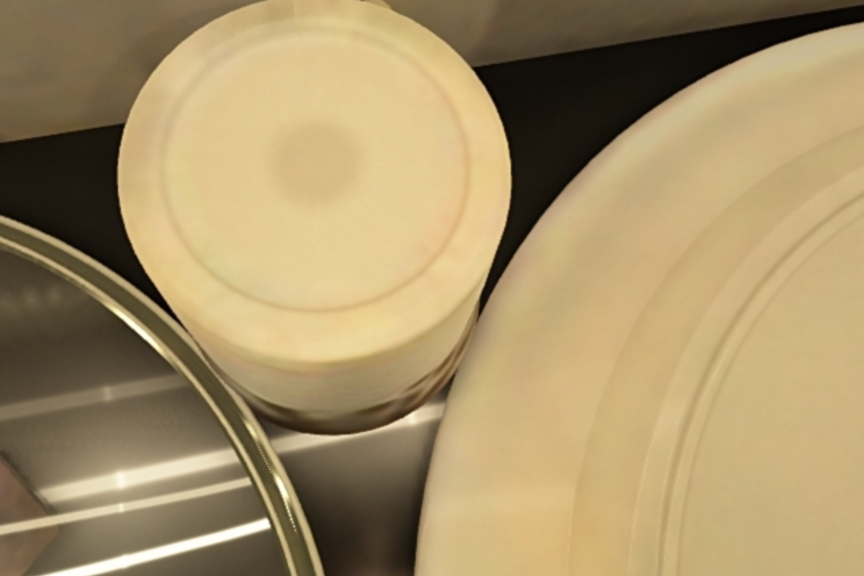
### Does a 10 cm opening suffice to grasp the small white cup across its width?
yes

### Along its longest axis, how long is the small white cup? Answer in centimetres. Number only.
8.0

